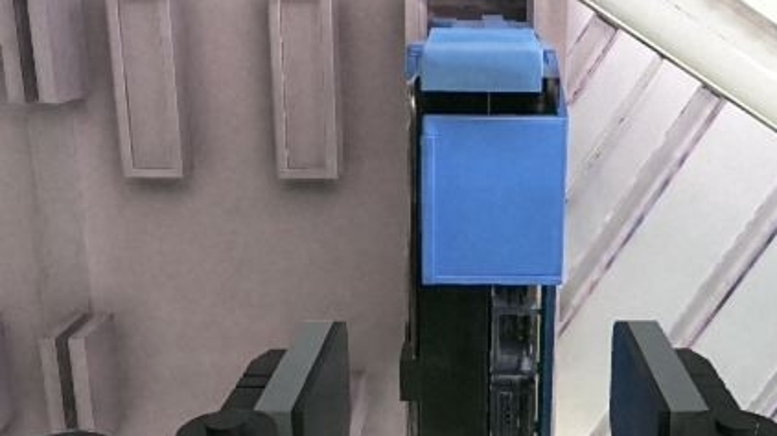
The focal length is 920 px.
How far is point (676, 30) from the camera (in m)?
0.287
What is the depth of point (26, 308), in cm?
30.8
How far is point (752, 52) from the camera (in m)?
0.301
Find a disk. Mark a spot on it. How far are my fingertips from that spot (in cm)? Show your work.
Where the fingertips would meet: pixel (479, 384), depth ≈ 15.4 cm
Disk: pixel (475, 332), depth ≈ 15.2 cm
Ahead = object depth - fingertip depth = 15.2 - 15.4 = -0.2 cm
Right of the fingertips ≈ -0.1 cm
Down from the fingertips ≈ -0.9 cm
Distance = sqrt(ahead^2 + right^2 + down^2) = sqrt((-0.2)^2 + (-0.1)^2 + (-0.9)^2) = 0.9 cm
